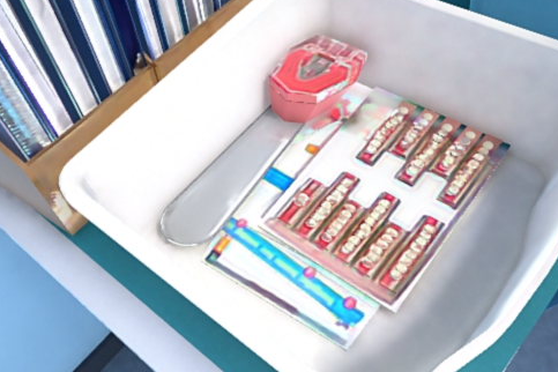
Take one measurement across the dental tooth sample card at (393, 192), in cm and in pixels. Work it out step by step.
True span: about 13.7 cm
Edge pixels: (325, 145), (451, 232)
Span in pixels = sqrt((451 - 325)^2 + (232 - 145)^2) = 153 px
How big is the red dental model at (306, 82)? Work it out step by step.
True span: about 9.2 cm
Edge pixels: (277, 114), (344, 42)
Span in pixels = sqrt((344 - 277)^2 + (114 - 42)^2) = 98 px
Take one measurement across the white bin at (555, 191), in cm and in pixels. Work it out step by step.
True span: about 31.2 cm
Edge pixels: (217, 32), (537, 287)
Span in pixels = sqrt((537 - 217)^2 + (287 - 32)^2) = 409 px
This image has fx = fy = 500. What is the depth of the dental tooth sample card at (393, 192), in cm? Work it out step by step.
Distance = focal length * true span / span in pixels = 500 * 13.7 / 153 = 44.8 cm
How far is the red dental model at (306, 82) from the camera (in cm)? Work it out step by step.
Distance = focal length * true span / span in pixels = 500 * 9.2 / 98 = 46.9 cm
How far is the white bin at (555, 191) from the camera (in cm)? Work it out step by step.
Distance = focal length * true span / span in pixels = 500 * 31.2 / 409 = 38.1 cm
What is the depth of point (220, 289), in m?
0.422
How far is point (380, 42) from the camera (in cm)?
46.8
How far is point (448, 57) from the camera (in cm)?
43.2
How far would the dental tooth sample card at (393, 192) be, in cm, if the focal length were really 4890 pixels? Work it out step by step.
Distance = focal length * true span / span in pixels = 4890 * 13.7 / 153 = 437.9 cm
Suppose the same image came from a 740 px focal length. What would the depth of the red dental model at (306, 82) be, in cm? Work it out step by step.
Distance = focal length * true span / span in pixels = 740 * 9.2 / 98 = 69.5 cm
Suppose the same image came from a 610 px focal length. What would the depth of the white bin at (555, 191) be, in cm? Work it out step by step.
Distance = focal length * true span / span in pixels = 610 * 31.2 / 409 = 46.5 cm
